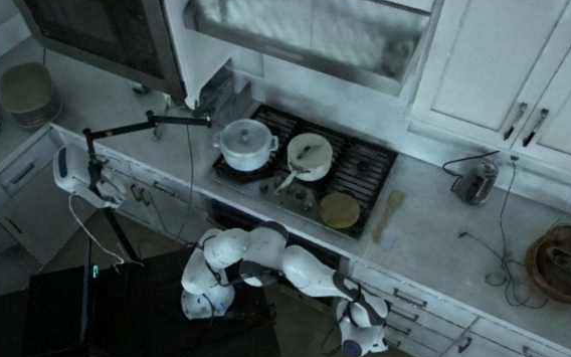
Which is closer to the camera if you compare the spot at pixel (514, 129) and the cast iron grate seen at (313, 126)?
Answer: Checking the spot at pixel (514, 129) against the cast iron grate seen at (313, 126), the one with less depth is the spot at pixel (514, 129).
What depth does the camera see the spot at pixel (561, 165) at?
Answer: The spot at pixel (561, 165) appears at a camera distance of 1.44 m.
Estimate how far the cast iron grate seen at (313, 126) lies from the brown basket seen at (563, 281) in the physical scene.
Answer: Going straight from the brown basket seen at (563, 281) to the cast iron grate seen at (313, 126) covers 1.28 m.
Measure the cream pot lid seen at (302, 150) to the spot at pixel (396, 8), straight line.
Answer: The distance separating the cream pot lid seen at (302, 150) and the spot at pixel (396, 8) is roughly 0.80 m.
